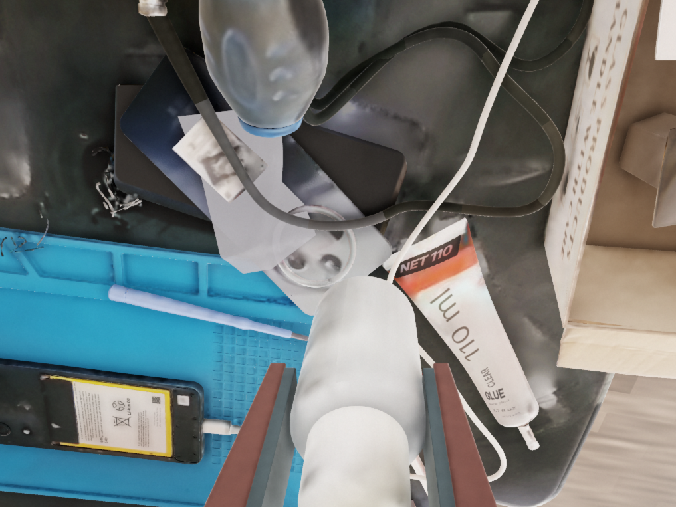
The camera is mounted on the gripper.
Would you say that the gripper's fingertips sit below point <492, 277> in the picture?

Yes.

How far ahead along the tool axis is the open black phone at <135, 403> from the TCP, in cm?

Depth-wise, along the approach, the open black phone at <135, 403> lies in front of the fingers by 20.8 centimeters.

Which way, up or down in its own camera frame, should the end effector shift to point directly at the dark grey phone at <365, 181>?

Judging by the wrist camera, the tool tip reaches alignment with the dark grey phone at <365, 181> by moving up.

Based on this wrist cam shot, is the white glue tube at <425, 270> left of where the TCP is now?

No.

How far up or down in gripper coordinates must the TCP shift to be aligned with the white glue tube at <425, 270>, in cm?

The up/down offset of the white glue tube at <425, 270> from the tool axis, in gripper coordinates, is 5.0 centimeters down.

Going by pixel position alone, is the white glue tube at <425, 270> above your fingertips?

Yes.

